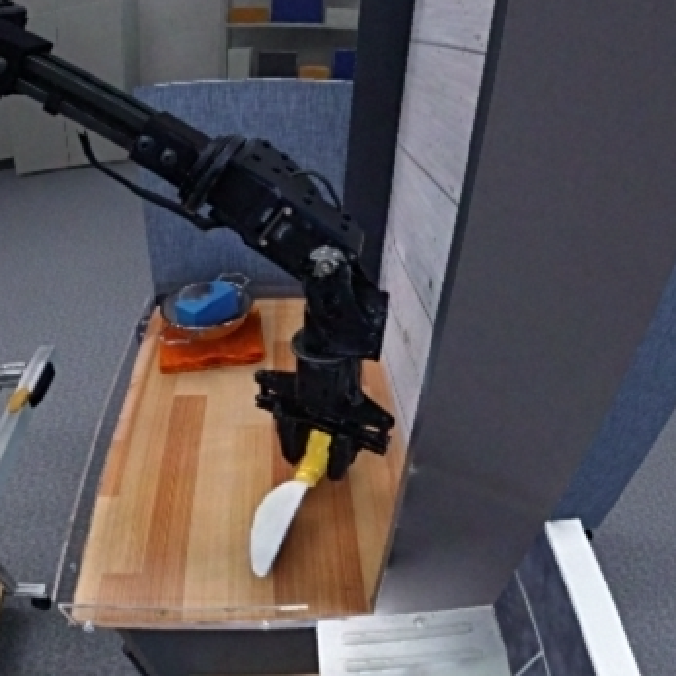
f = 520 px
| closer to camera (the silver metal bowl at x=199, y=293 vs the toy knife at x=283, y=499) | the toy knife |
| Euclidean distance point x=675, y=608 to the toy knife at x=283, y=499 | 107.1 centimetres |
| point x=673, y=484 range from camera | 120.1 centimetres |
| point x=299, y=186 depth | 26.3 centimetres |
